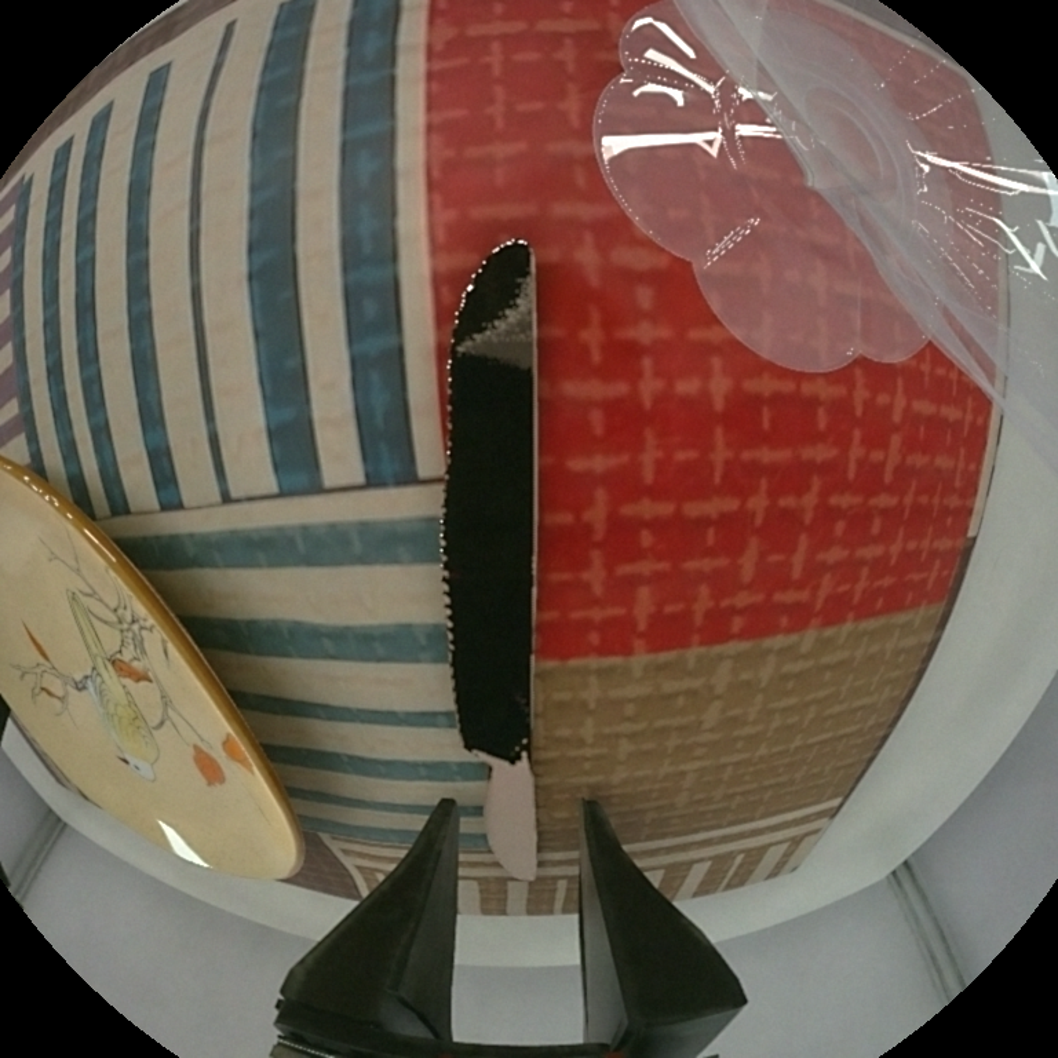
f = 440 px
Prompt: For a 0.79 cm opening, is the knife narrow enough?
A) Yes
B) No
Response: B

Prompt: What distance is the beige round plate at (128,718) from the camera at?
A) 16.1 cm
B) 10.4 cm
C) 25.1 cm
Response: B

